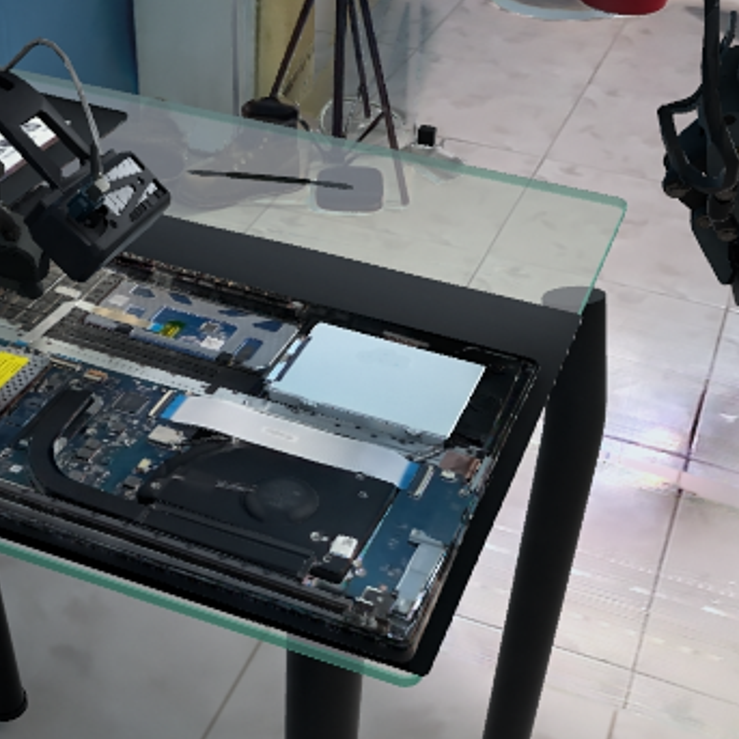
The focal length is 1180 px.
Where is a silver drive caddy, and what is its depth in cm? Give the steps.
Pixel: (414, 403)
Edge pixels: (282, 358), (465, 407)
Apparent size = √((465 − 282)² + (407 − 358)²) = 189 px
Actual size ≈ 11.0 cm
Depth = focal length × actual size ÷ apparent size = 1180 × 11.0 ÷ 189 = 68.7 cm
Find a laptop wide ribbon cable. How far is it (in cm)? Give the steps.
Pixel: (369, 464)
Edge pixels: (172, 402), (415, 474)
Apparent size = √((415 − 172)² + (474 − 402)²) = 253 px
Actual size ≈ 14.1 cm
Depth = focal length × actual size ÷ apparent size = 1180 × 14.1 ÷ 253 = 65.8 cm
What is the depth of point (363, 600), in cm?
54.0
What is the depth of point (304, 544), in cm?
56.3
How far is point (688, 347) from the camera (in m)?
2.05
